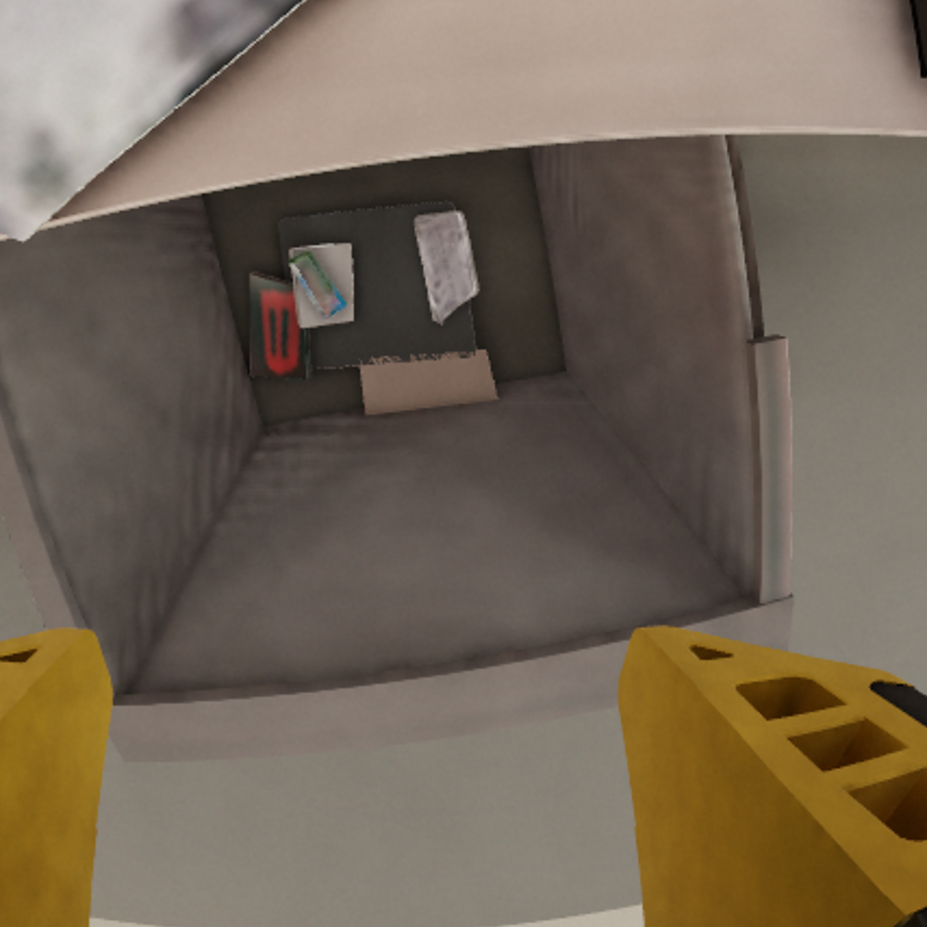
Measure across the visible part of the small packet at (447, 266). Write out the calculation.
Real size ≈ 11.0 cm
Opposite edges: (437, 213), (456, 307)
Size in pixels = √((456 − 437)² + (307 − 213)²) = 96 px
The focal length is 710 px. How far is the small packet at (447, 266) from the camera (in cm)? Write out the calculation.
Distance = focal length × real size ÷ size in pixels = 710 × 11.0 ÷ 96 = 81.4 cm
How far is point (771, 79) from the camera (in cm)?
17.7
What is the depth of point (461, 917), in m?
1.413
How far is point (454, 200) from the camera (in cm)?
81.7
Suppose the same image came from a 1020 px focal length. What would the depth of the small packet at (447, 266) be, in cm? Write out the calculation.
Distance = focal length × real size ÷ size in pixels = 1020 × 11.0 ÷ 96 = 116.9 cm
